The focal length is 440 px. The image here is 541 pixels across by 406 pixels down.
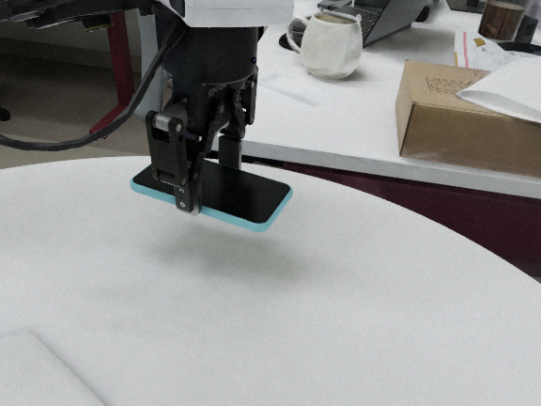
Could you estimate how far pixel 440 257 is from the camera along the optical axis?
0.453 metres

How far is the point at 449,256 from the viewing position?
17.95 inches

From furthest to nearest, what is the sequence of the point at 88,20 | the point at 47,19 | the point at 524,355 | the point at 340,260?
the point at 340,260
the point at 524,355
the point at 88,20
the point at 47,19

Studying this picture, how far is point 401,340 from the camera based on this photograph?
0.369 m

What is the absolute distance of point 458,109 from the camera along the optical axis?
565 millimetres

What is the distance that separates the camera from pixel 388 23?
1.010 meters

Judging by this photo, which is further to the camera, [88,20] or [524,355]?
[524,355]

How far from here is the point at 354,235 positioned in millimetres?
475

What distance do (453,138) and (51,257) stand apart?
49.9 centimetres

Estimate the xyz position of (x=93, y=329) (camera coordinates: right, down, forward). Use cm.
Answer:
(-14.2, 10.2, 36.5)

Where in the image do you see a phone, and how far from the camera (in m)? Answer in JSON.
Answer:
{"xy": [233, 195], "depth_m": 0.407}

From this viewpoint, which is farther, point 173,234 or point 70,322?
point 173,234

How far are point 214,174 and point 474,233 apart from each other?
0.434 metres

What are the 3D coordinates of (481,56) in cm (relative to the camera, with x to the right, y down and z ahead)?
(42.8, -29.6, 87.9)

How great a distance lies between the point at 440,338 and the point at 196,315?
8.20 inches

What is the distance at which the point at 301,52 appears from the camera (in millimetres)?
851

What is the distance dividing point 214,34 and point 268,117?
39.8 centimetres

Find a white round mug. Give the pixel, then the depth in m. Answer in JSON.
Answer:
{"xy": [329, 51], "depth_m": 0.796}

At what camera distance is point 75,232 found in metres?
0.456
